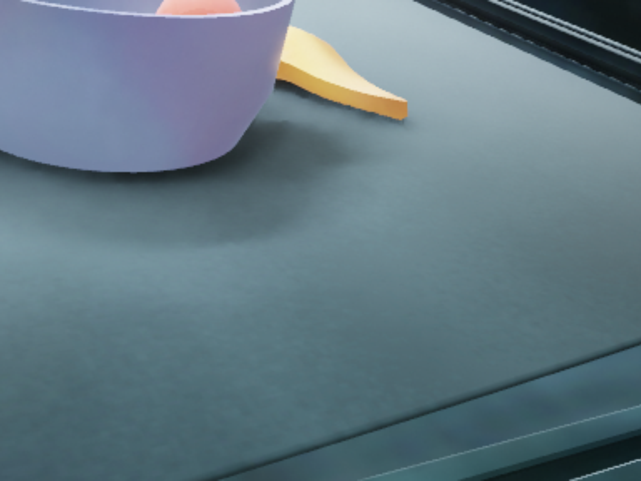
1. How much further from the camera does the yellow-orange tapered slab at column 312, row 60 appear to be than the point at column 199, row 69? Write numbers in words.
twelve centimetres
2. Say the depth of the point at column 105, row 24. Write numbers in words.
twenty-six centimetres
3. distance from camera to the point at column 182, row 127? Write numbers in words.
twenty-nine centimetres
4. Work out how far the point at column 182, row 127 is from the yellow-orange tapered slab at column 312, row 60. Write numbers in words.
twelve centimetres
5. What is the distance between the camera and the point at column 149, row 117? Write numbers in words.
twenty-eight centimetres
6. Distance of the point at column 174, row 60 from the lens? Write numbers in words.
twenty-seven centimetres
